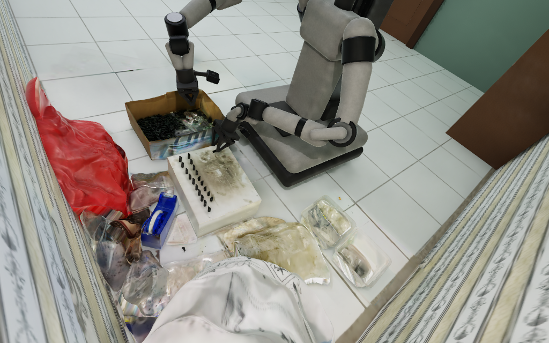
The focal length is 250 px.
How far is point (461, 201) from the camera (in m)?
1.333
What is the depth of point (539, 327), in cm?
33.6
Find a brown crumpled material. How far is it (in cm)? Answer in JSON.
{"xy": [124, 234], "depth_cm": 76.5}
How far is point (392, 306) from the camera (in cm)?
84.3
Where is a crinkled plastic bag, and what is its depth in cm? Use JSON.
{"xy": [138, 285], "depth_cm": 69.9}
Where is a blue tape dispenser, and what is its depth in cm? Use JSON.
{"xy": [158, 239], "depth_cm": 77.1}
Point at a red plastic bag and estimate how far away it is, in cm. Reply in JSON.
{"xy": [89, 157], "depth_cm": 76.6}
